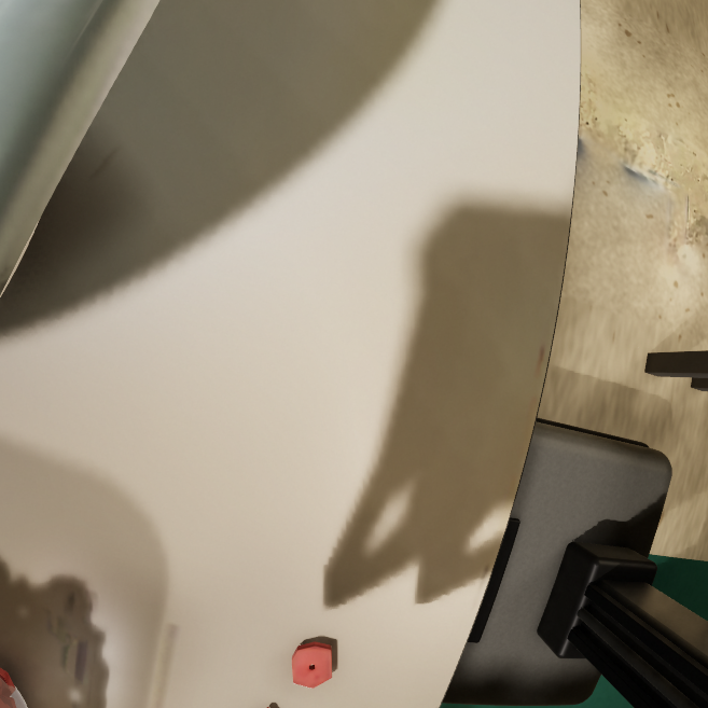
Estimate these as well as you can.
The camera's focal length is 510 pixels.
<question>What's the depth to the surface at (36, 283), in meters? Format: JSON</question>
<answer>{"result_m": 0.146}</answer>
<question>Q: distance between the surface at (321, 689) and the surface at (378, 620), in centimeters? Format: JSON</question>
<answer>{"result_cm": 3.4}</answer>
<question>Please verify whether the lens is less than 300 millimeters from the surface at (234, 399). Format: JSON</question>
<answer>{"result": true}</answer>
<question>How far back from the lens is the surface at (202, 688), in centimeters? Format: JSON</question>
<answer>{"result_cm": 14.7}</answer>
